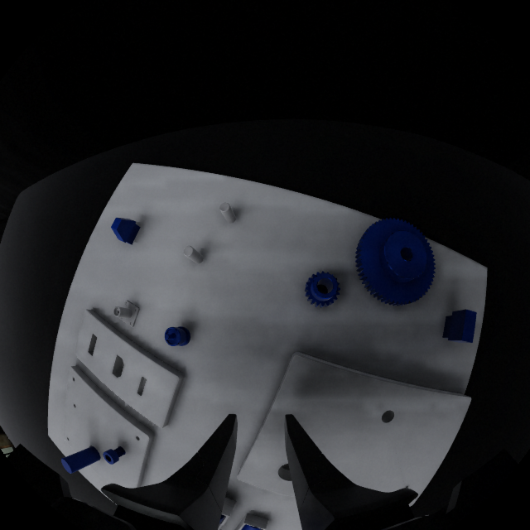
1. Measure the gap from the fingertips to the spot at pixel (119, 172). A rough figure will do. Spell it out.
twenty-nine centimetres
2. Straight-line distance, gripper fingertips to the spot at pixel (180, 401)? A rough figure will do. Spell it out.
seven centimetres
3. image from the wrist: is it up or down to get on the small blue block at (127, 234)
up
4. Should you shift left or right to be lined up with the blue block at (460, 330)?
right
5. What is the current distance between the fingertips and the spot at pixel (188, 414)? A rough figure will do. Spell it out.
seven centimetres
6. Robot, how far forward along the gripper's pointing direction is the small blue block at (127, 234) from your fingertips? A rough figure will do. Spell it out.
eight centimetres
